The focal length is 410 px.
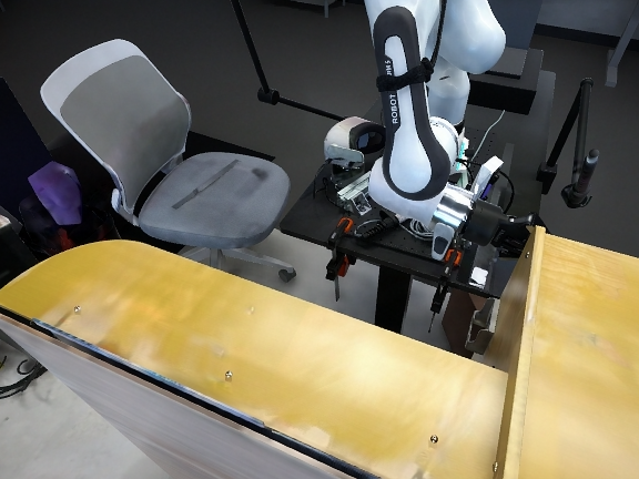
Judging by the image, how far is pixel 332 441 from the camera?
40.6 centimetres

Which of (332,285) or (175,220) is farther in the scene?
(332,285)

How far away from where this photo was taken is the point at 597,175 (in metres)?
2.201

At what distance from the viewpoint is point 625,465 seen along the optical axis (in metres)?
0.356

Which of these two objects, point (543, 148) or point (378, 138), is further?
point (543, 148)

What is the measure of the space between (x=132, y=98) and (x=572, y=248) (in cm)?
139.0

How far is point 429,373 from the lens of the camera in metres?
0.449

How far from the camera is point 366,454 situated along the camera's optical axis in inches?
15.62

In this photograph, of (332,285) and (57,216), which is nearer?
(57,216)

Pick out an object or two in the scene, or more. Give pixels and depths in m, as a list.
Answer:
- gray strip (189, 197): 1.490 m
- headset (364, 136): 1.085 m
- chair (104, 88): 1.337 m

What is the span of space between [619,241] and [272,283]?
1649 mm

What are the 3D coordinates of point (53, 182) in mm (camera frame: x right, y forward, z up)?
(-840, 1373, 182)

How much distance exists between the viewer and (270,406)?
0.434m

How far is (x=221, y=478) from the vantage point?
2.383ft

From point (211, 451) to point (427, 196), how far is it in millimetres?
470

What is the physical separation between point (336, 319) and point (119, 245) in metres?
0.333

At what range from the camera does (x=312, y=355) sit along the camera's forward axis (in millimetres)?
471

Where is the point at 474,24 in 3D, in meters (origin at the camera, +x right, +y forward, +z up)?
(0.288, 0.741, 0.399)
